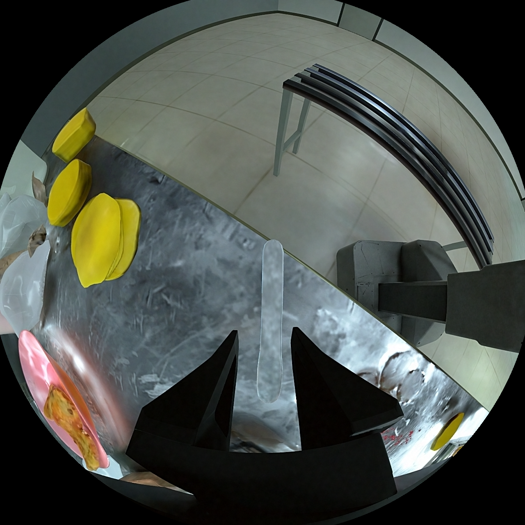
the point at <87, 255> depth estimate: 12.5 centimetres.
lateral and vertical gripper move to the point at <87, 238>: 17.4 centimetres left, 5.6 centimetres up.
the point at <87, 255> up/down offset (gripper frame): 4.1 centimetres up.
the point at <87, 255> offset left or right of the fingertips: 17.0 centimetres left.
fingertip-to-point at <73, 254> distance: 22.3 centimetres.
